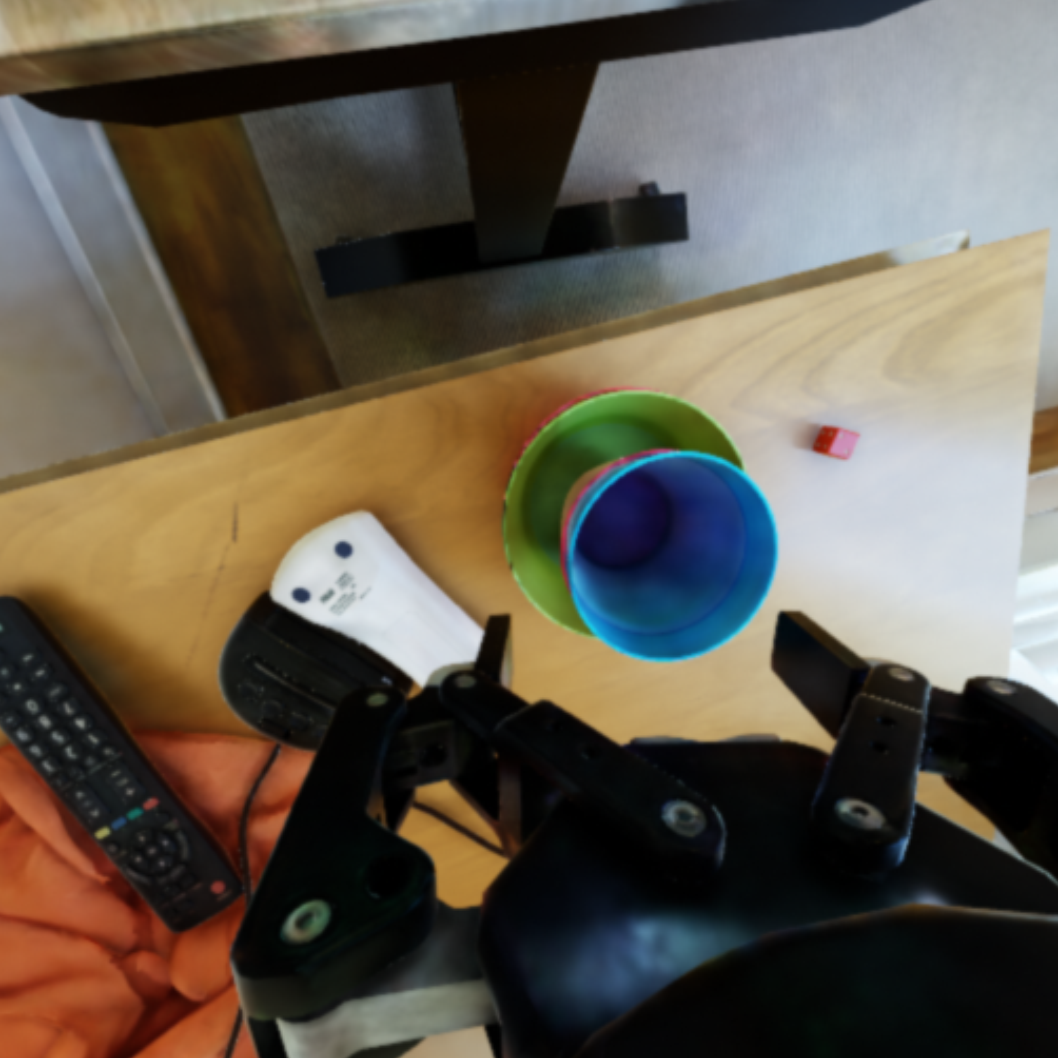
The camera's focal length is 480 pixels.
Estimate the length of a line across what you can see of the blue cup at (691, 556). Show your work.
Actual size ≈ 9.3 cm
Opposite edges: (567, 556), (777, 556)
Apparent size = 777 − 567 = 210 px
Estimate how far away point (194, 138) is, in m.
0.805
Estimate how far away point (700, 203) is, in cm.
90.0
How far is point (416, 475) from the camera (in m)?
0.268
